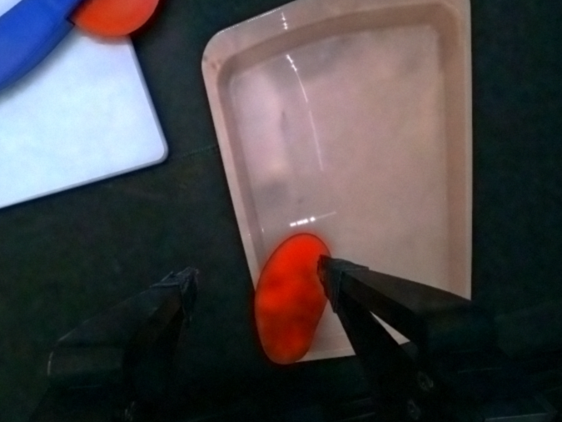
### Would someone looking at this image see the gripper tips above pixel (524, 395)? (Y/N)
Y.

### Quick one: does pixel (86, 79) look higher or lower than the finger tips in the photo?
Higher.

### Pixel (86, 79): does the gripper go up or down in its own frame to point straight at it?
Up.

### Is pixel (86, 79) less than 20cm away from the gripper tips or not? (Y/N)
Y.

